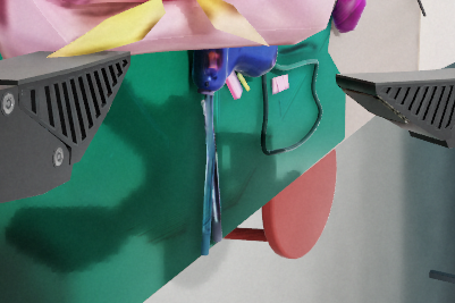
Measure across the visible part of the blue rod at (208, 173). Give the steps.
True size ≈ 13.9 cm
Edge pixels: (206, 255), (210, 95)
Apparent size = √((210 − 206)² + (255 − 95)²) = 160 px
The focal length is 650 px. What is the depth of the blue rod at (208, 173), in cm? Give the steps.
Depth = focal length × true size ÷ apparent size = 650 × 13.9 ÷ 160 = 56.5 cm
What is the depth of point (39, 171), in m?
0.155
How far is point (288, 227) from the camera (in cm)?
139.1
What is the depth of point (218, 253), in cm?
198.6
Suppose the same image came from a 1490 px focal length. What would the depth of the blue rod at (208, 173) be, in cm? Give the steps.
Depth = focal length × true size ÷ apparent size = 1490 × 13.9 ÷ 160 = 129.4 cm
